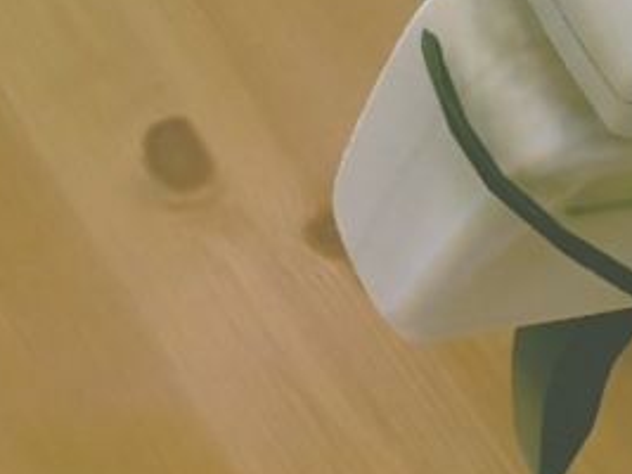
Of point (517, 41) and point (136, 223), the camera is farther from point (136, 223).
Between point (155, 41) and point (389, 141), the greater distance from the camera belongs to point (155, 41).
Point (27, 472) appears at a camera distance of 94 centimeters.
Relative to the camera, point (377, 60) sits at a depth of 103 centimeters.
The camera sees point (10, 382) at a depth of 96 centimeters.
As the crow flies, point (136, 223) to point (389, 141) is 38 centimeters.
